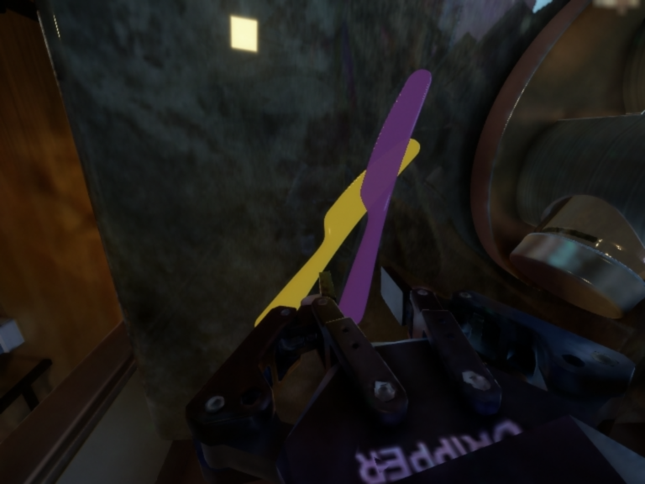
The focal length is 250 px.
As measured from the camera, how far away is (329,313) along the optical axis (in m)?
0.110

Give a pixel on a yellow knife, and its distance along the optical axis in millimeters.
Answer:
[345,212], 161 millimeters

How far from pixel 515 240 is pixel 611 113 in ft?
0.254

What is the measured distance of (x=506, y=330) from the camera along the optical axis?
10.1 centimetres

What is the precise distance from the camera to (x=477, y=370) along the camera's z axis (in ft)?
0.237

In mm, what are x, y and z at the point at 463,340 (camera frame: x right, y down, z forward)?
(48, 34, 84)

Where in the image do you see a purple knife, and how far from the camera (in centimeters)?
(414,98), 13.3 centimeters

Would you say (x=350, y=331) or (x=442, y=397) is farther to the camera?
(x=350, y=331)

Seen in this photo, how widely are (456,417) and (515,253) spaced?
0.089 meters

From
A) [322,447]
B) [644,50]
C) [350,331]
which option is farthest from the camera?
[644,50]

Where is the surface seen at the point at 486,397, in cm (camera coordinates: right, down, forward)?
(4.2, 4.0, 6.4)

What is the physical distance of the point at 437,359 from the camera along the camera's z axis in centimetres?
8.2

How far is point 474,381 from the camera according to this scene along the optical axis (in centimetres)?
6.8

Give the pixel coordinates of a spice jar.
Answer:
[590, 236]

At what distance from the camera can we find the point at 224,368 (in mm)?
83

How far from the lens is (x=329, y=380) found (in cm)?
8.1

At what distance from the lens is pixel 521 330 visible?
9.6 centimetres

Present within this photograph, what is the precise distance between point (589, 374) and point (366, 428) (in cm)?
6.9

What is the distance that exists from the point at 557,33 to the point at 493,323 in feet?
0.451

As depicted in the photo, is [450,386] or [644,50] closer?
[450,386]
